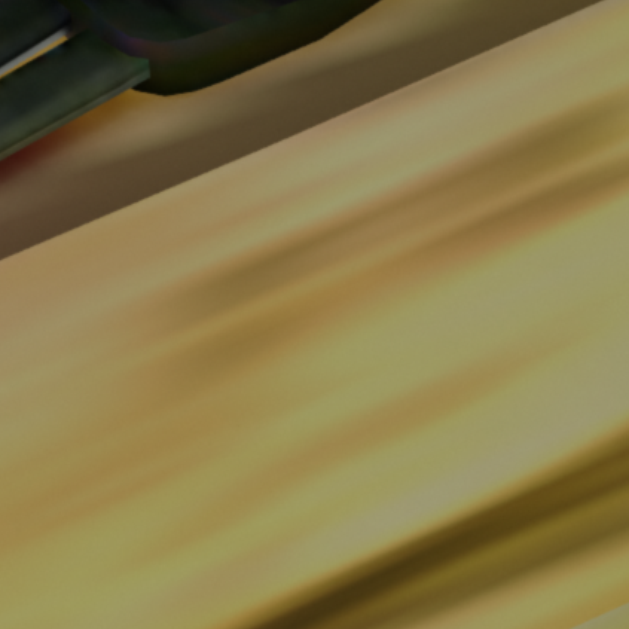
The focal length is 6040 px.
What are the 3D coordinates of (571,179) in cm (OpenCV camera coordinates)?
(2.6, -1.4, 61.3)

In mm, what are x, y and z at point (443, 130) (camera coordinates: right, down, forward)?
(13, -19, 619)

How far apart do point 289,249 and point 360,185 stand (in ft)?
0.04

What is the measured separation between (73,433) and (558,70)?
6.7cm

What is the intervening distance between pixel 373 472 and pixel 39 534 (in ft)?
0.11

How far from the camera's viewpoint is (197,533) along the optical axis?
23.06 inches

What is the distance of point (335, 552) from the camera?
22.95 inches

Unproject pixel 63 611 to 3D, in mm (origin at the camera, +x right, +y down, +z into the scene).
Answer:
(-24, 29, 580)

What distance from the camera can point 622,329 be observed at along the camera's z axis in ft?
1.97

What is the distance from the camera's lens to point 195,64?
66.0 centimetres

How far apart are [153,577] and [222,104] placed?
9.4 cm

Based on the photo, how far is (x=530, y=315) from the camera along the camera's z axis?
60.2 cm

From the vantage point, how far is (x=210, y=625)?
22.76 inches

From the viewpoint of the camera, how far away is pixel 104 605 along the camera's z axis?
58.0 cm

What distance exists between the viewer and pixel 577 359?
59.8 centimetres

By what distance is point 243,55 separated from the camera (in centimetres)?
66.3
